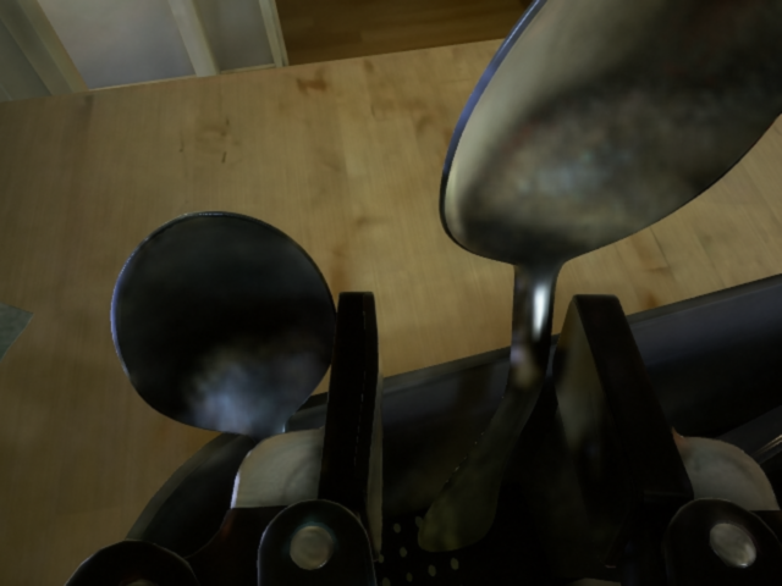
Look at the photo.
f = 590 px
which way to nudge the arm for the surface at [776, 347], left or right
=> Right
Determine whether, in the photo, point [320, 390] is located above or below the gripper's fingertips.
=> Below
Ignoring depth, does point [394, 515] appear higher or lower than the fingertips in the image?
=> Lower
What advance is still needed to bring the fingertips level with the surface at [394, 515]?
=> 0.02 metres
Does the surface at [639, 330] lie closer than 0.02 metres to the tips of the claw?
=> No
